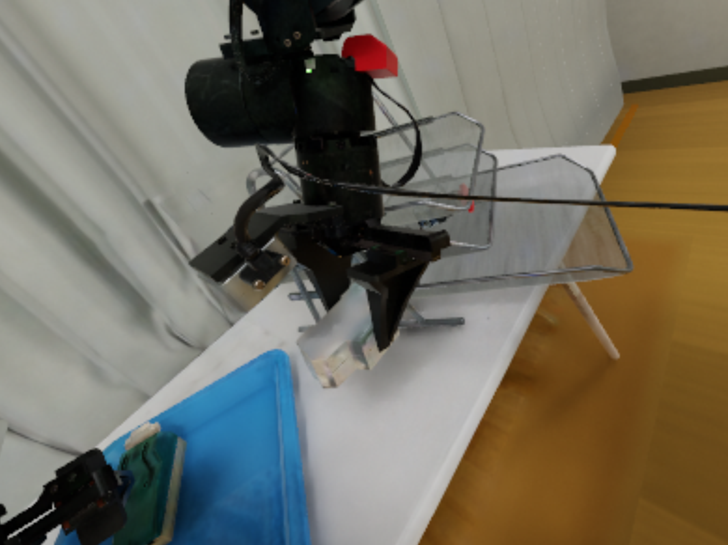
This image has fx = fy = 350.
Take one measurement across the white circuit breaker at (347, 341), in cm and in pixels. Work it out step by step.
Real size ≈ 5.7 cm
Opposite edges: (322, 317), (373, 367)
Size in the image = √((373 − 322)² + (367 − 317)²) = 71 px
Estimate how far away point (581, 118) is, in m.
1.73
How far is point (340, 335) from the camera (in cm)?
25.8
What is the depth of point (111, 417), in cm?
50.0
